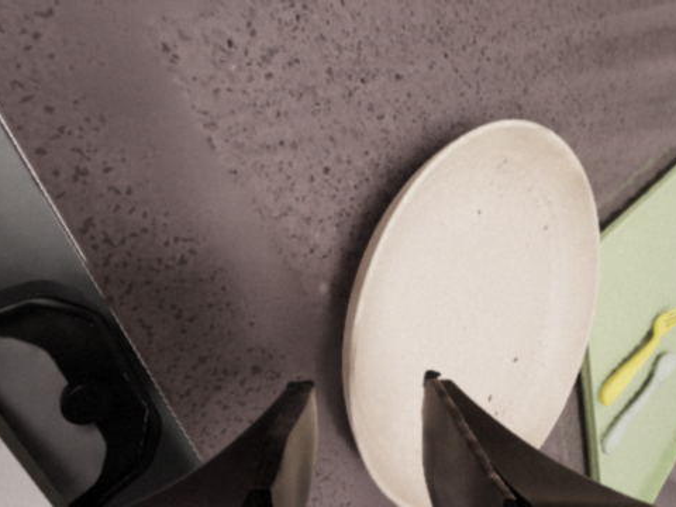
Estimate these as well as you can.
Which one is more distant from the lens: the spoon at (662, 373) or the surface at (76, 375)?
My answer is the surface at (76, 375).
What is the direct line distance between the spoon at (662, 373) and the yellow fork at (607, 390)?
roughly 148 millimetres
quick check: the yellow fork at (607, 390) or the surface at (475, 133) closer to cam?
The surface at (475, 133), by the look of it.
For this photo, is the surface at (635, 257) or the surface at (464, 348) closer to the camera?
The surface at (464, 348) is closer to the camera.
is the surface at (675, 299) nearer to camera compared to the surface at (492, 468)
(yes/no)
No.
